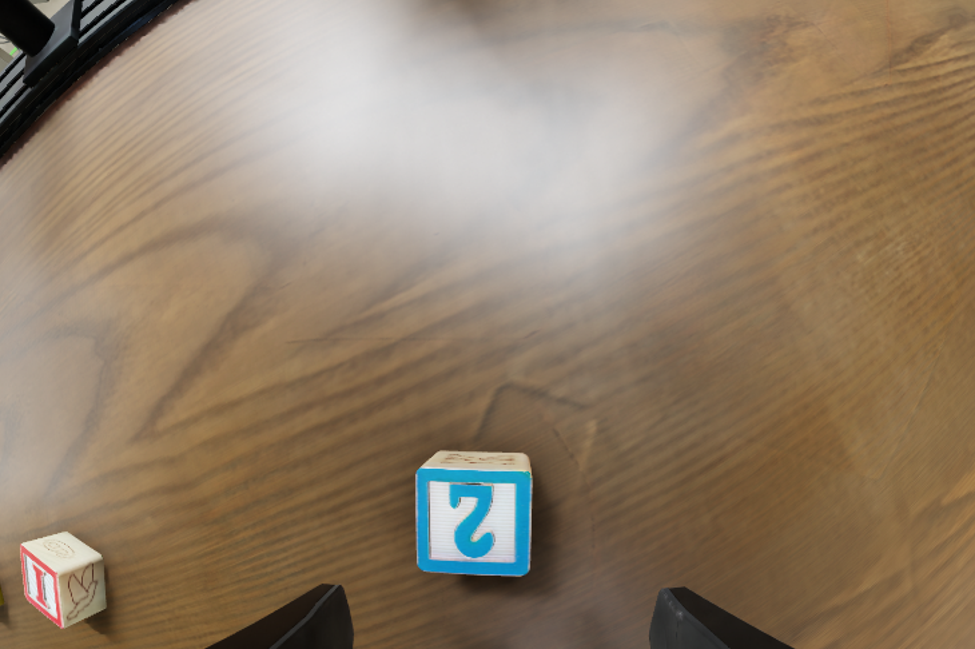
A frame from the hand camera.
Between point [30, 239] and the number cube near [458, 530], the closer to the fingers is the number cube near [458, 530].
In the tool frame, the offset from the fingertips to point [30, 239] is 24.7cm left, 7.5cm up and 10.2cm forward.
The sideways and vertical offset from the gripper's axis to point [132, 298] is 15.3cm left and 4.5cm up.
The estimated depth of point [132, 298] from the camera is 15.9cm.
